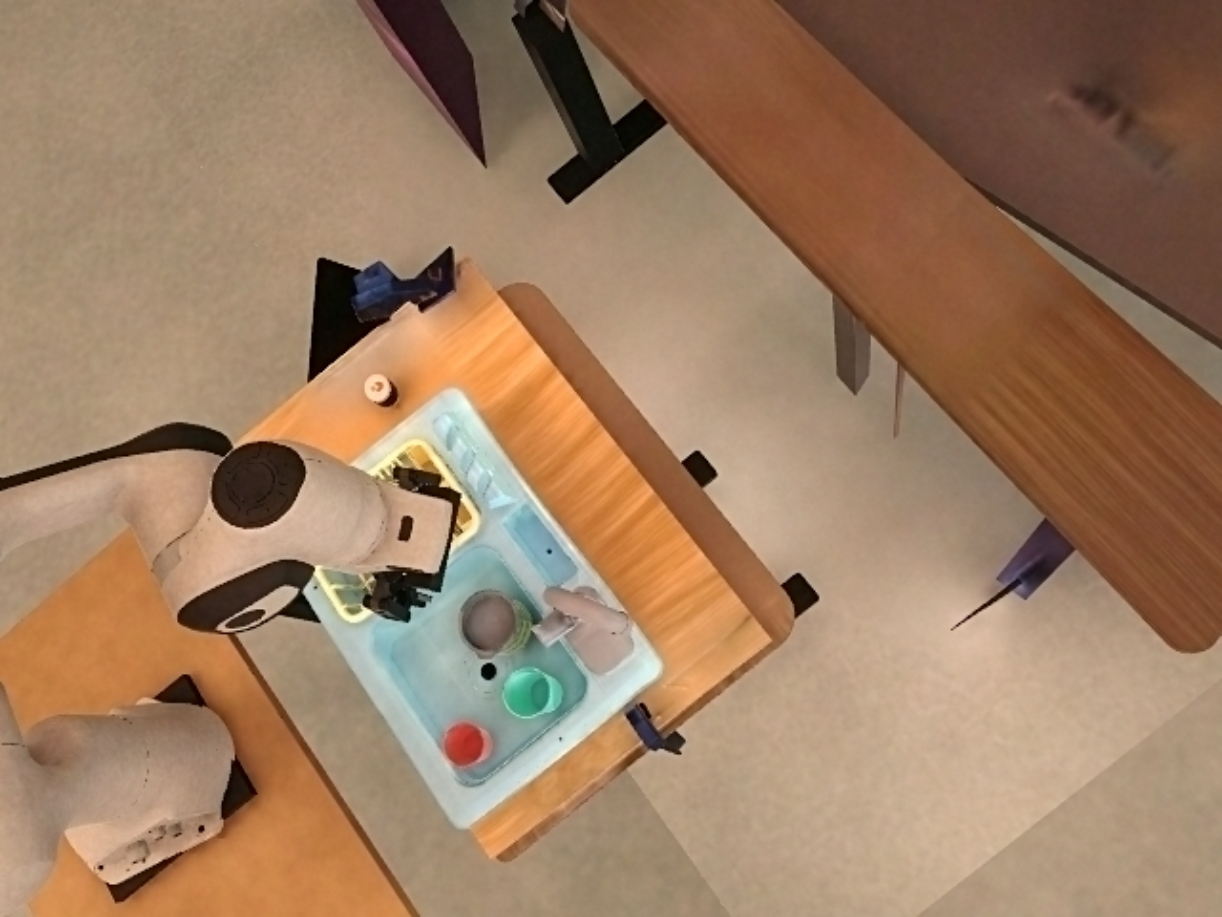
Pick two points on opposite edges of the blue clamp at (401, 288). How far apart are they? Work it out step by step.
Real size: about 12.7 cm
Edge pixels: (351, 298), (454, 279)
Size in pixels = sqrt((454 - 351)^2 + (298 - 279)^2) = 105 px
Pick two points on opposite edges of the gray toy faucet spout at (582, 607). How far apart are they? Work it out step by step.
Real size: about 8.5 cm
Edge pixels: (544, 591), (631, 628)
Size in pixels = sqrt((631 - 544)^2 + (628 - 591)^2) = 95 px
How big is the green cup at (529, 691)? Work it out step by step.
Real size: about 5.9 cm
Edge pixels: (504, 700), (558, 682)
Size in pixels = sqrt((558 - 504)^2 + (700 - 682)^2) = 57 px
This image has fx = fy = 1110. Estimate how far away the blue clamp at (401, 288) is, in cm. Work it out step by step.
Distance = focal length * real size / size in pixels = 1110 * 12.7 / 105 = 134.3 cm
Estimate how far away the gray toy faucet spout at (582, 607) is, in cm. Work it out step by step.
Distance = focal length * real size / size in pixels = 1110 * 8.5 / 95 = 99.3 cm
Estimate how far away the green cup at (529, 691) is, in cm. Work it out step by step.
Distance = focal length * real size / size in pixels = 1110 * 5.9 / 57 = 114.9 cm
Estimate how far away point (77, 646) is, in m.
1.379
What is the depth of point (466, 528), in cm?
118.8
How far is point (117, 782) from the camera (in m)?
1.109
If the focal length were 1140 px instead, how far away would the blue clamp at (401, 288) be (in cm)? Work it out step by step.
Distance = focal length * real size / size in pixels = 1140 * 12.7 / 105 = 137.9 cm
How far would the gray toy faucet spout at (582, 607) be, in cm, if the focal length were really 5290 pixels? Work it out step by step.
Distance = focal length * real size / size in pixels = 5290 * 8.5 / 95 = 473.3 cm
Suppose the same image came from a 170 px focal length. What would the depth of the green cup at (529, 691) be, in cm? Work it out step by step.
Distance = focal length * real size / size in pixels = 170 * 5.9 / 57 = 17.6 cm
